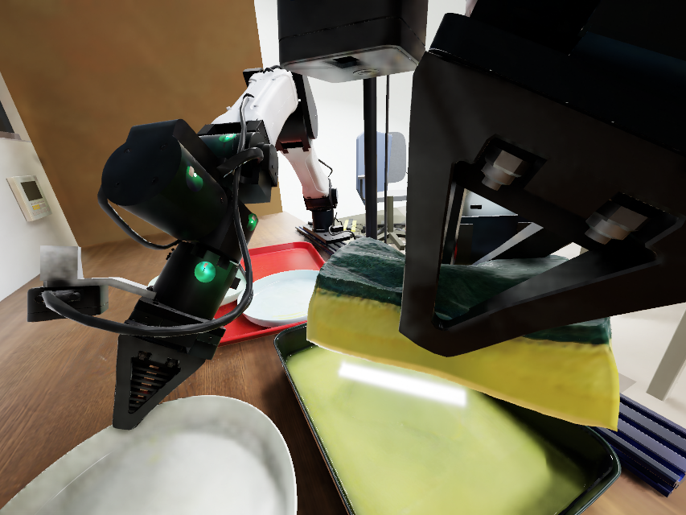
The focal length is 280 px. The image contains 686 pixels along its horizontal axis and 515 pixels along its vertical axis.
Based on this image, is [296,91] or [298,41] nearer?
[298,41]

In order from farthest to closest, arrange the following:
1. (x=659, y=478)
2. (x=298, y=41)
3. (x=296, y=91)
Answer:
1. (x=296, y=91)
2. (x=659, y=478)
3. (x=298, y=41)

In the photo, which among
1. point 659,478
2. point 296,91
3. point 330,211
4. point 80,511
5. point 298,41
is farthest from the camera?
point 330,211

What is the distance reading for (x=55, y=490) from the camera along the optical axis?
181mm

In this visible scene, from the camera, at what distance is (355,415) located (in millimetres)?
274

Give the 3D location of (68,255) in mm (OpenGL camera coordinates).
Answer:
(-194, 1, -186)

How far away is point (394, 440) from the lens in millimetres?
250

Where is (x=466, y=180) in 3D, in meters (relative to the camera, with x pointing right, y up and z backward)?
(0.031, 0.020, -0.074)

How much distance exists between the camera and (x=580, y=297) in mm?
63

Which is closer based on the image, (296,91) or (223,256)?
(223,256)

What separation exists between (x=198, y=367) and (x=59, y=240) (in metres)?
1.061

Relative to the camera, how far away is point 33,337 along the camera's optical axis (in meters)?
0.447

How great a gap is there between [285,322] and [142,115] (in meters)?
1.018

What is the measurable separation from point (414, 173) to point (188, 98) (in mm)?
1234

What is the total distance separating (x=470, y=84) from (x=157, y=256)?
96.4 cm

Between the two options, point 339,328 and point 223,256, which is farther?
point 223,256

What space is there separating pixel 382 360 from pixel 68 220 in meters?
1.324

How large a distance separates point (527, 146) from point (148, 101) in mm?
1263

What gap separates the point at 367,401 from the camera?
28.9cm

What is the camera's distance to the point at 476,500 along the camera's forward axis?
0.680 feet

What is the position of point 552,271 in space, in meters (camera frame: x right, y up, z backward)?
(0.051, -0.003, -0.073)

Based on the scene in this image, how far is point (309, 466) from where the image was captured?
24.2 cm

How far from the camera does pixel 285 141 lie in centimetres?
49.7
